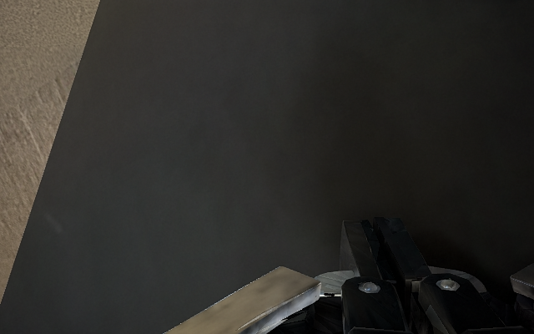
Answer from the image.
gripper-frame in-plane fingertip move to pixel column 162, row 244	72 mm to the left and 30 mm down
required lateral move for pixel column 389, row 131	right
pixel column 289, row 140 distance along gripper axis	73 mm
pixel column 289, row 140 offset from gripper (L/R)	21 mm to the left
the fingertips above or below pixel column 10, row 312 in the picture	above
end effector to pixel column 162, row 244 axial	68 mm
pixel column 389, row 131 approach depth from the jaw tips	47 mm
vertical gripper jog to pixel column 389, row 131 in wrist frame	23 mm up
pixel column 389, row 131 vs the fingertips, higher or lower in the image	higher
